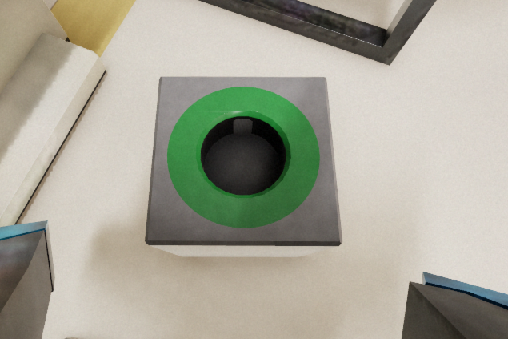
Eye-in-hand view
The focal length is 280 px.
Give the lateral move that would center the gripper on the spot at (349,45). Give it in m. Number only. Use signs: + is right.

+0.081

I want to point straight at the spot at (349,45). In my camera view, up or down?

up

Relative to the gripper, is the spot at (154,194) on the left? Write 1 for yes and 0 for no.

1

In which direction and by how much should the end effector translate sideways to align with the spot at (208,98)? Give it in m. Number only. Positive means right.

-0.010

From the hand camera, give the cube's vertical offset from the gripper centerline. Give it in m. Number only. Use signs: + is down.

-0.020

Determine if the end effector, advanced 0.1 m along its pointing direction, would still be short of the cube. Write 1 for yes and 0 for no.

0

